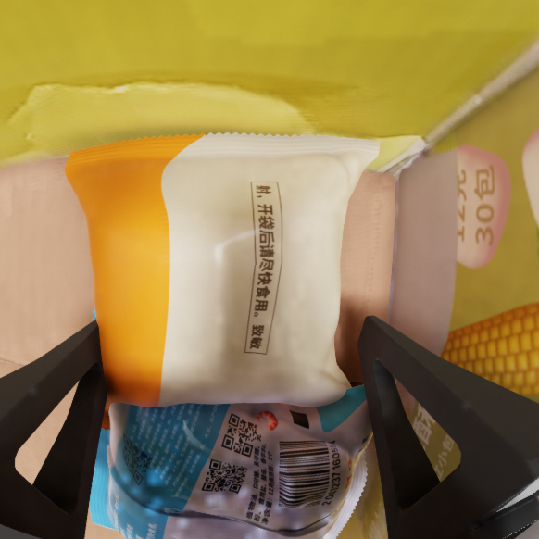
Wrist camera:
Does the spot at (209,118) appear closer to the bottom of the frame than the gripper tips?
no
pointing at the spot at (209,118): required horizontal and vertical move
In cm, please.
left 0.9 cm and up 6.2 cm
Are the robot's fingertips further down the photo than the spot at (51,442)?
no
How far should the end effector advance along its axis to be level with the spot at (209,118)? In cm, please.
3.1 cm
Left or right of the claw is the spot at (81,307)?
left
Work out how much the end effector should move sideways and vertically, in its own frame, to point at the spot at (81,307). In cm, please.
left 6.6 cm and down 1.4 cm
